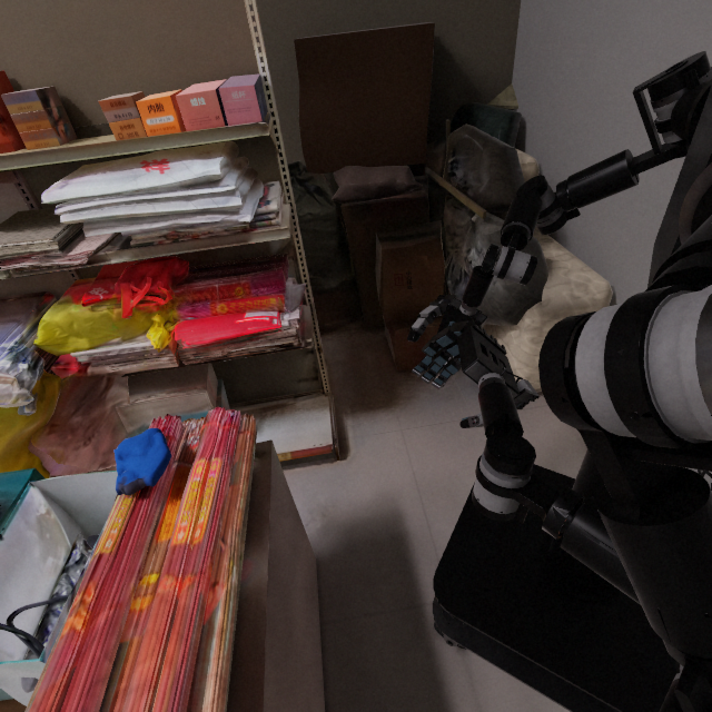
**How far is the spot at pixel (579, 708) away from the brown cardboard box at (415, 256)?**
Approximately 1.76 m.

**If I drew a straight line from the spot at pixel (477, 543) to the red bag at (135, 278), how long would it be?**
Approximately 1.41 m.

**Range to the spot at pixel (579, 708)?**
Approximately 1.04 m.

**Distance of the red bag at (135, 278) from the lens?**
Approximately 1.44 m.

**From where this photo was taken, how far away is the white parcel at (179, 168)?**
Approximately 1.17 m.

**Which one is closer up, the brown cardboard box at (415, 256) or the spot at pixel (477, 543)?**
The spot at pixel (477, 543).

**please estimate depth for the spot at pixel (294, 505)**
Approximately 1.37 m.

